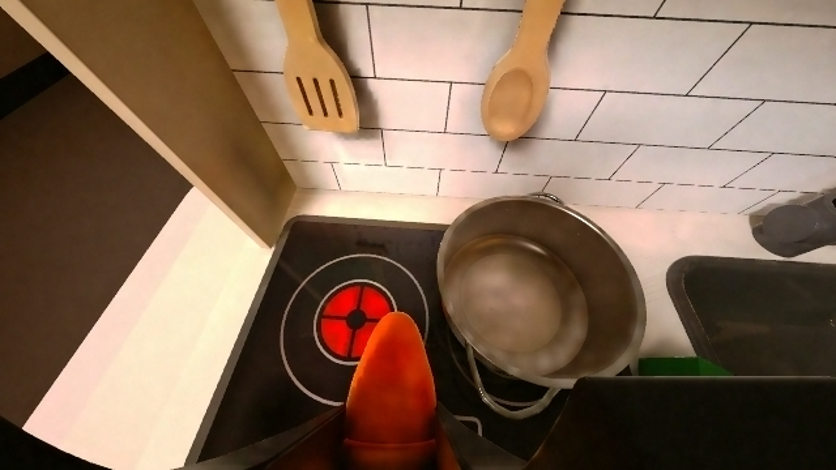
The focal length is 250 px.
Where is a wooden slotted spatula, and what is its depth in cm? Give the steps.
Position in the image: (312, 89)
Opposite edges: (283, 77), (339, 58)
Apparent size = sqrt((339 - 283)**2 + (77 - 58)**2) = 59 px
Real size ~ 3.5 cm
Distance from the camera = focal length * real size / apparent size = 250 * 3.5 / 59 = 14.8 cm
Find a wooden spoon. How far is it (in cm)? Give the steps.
Position in the image: (528, 88)
Opposite edges: (500, 60), (551, 76)
Apparent size = sqrt((551 - 500)**2 + (76 - 60)**2) = 53 px
Real size ~ 2.7 cm
Distance from the camera = focal length * real size / apparent size = 250 * 2.7 / 53 = 12.7 cm
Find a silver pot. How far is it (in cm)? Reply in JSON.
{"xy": [546, 297], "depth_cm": 19.9}
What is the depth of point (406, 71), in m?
0.16
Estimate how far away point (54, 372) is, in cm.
65.3
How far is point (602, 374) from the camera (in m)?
0.13
